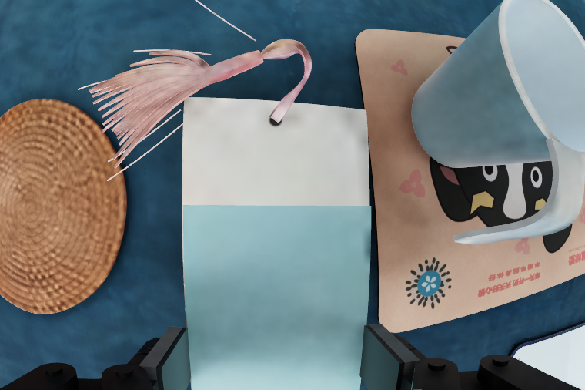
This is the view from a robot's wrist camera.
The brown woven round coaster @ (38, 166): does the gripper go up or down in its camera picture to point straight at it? up
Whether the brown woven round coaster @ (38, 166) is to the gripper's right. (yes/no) No.
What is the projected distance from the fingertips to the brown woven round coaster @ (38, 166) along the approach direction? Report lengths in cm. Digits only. 6.9
